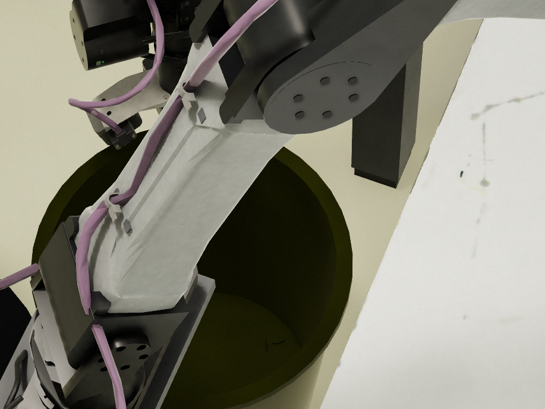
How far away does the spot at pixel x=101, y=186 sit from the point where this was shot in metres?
1.86
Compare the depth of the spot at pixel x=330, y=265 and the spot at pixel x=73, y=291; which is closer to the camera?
spot at pixel x=73, y=291
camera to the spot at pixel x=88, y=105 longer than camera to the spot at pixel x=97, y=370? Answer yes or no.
yes
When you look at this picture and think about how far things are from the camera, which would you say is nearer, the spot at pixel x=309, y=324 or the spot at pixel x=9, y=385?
spot at pixel x=9, y=385
